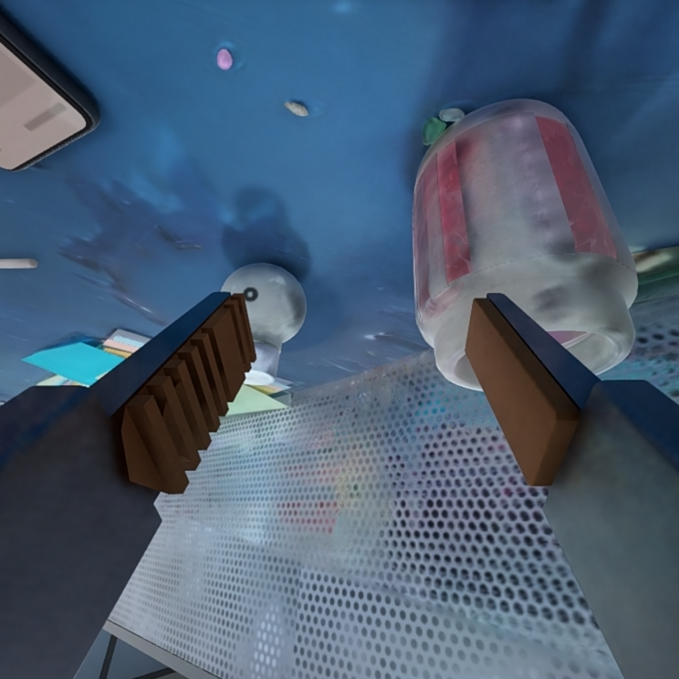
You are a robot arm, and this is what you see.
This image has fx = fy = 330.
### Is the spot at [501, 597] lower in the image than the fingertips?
Yes.

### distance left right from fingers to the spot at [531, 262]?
57 millimetres right.

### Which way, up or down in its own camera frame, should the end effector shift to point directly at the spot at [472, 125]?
Up.

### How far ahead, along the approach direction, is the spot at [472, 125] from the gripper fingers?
111 millimetres.

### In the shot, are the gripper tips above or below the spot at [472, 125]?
Below.

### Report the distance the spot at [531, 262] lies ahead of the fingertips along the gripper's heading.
42 millimetres.

